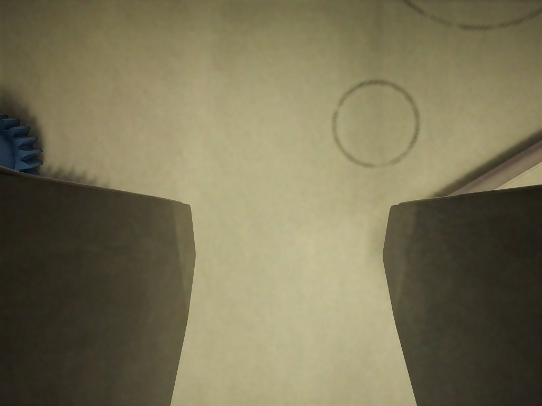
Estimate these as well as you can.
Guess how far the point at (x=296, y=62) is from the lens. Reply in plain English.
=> About 16.7 centimetres.
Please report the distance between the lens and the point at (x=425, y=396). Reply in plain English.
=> That's 8.1 centimetres.
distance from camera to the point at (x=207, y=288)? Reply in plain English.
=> 17.6 centimetres.
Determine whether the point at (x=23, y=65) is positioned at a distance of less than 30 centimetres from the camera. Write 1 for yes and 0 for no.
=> 1
